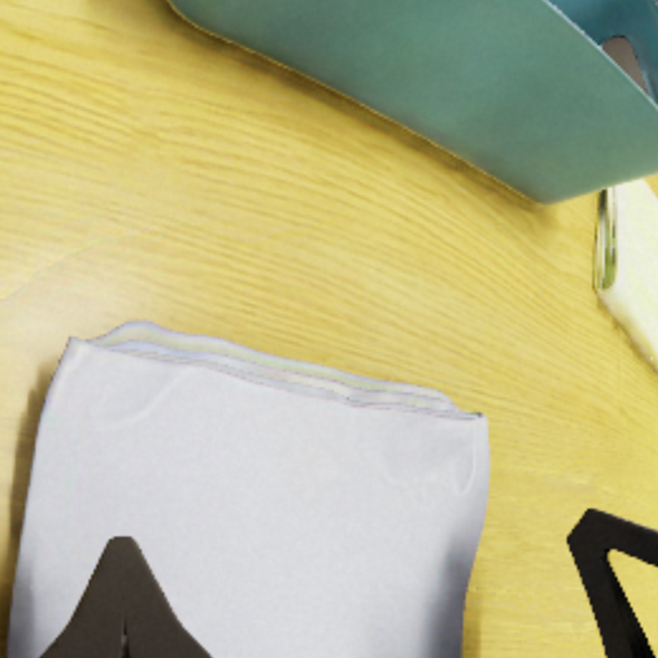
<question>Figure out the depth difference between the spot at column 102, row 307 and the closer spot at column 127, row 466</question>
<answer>The camera's distance to the spot at column 102, row 307 is greater than its distance to the spot at column 127, row 466 by 37 millimetres.</answer>
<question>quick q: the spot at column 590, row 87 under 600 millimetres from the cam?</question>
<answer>yes</answer>
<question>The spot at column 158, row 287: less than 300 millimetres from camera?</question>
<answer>yes</answer>
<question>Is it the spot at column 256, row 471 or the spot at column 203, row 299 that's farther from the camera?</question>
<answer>Seen from the camera, of the spot at column 256, row 471 and the spot at column 203, row 299 the further one is the spot at column 203, row 299.</answer>
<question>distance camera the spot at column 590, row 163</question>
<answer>The camera sees the spot at column 590, row 163 at a depth of 305 millimetres.</answer>
